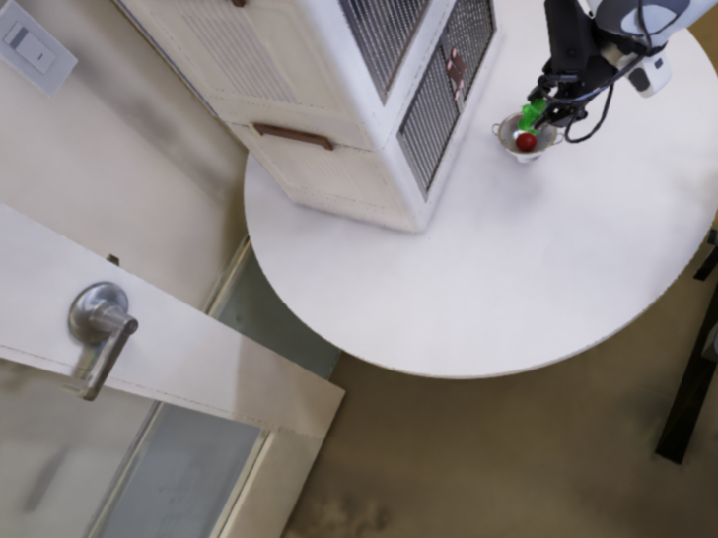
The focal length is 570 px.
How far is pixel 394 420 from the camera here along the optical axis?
5.374 ft

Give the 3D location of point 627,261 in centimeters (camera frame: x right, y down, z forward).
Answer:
(43.4, -1.2, 88.6)

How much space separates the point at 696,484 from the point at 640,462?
13.2 cm

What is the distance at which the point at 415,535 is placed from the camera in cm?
150.2

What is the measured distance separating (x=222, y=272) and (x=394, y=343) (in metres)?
0.521

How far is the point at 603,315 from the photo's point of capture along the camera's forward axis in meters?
0.867

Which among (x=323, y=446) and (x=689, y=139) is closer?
(x=689, y=139)

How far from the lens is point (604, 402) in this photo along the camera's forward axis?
1.473 metres

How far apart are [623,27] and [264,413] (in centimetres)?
106.9

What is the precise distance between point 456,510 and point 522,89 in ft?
3.538

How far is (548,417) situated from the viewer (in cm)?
150.5

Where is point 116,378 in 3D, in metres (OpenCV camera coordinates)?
(-0.377, 0.173, 0.915)

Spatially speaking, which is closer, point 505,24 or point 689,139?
point 689,139

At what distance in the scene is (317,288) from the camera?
3.445ft

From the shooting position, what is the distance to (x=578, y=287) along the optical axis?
2.939 ft

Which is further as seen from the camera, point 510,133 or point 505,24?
point 505,24

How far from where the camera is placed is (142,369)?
3.137 ft
